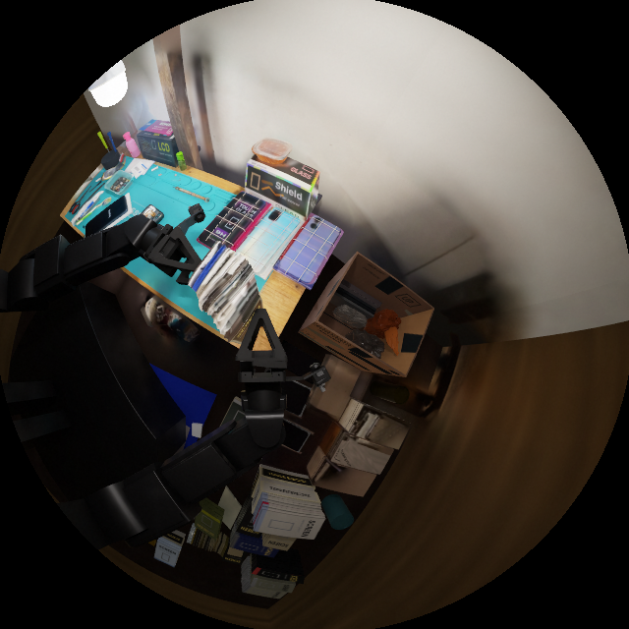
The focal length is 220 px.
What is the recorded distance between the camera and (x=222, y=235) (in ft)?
1.43

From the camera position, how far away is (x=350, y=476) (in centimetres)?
53.2

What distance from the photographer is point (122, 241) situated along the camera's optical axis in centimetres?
27.5

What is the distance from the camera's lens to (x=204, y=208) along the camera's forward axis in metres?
0.45

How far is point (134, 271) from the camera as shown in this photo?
0.39 meters

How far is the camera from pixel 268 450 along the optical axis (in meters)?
0.28

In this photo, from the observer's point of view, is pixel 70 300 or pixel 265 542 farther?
pixel 265 542

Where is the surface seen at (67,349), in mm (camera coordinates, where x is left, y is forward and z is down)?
(647, 307, 91)

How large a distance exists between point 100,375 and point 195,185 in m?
0.54

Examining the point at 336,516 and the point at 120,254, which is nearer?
the point at 120,254

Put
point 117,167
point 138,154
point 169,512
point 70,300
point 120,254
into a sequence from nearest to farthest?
point 169,512
point 120,254
point 70,300
point 117,167
point 138,154

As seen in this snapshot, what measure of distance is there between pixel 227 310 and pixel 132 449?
0.45m

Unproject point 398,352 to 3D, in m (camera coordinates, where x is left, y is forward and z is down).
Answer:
(-0.229, 0.565, 0.103)

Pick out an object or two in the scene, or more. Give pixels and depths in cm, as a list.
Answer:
- big brown carton (416, 320): 58.7 cm
- thin packet (222, 277): 27.9 cm

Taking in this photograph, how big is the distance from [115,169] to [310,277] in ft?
2.46

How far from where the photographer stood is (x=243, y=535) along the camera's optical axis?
461mm

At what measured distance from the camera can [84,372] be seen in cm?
31.5

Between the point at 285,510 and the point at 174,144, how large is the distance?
98.7 cm
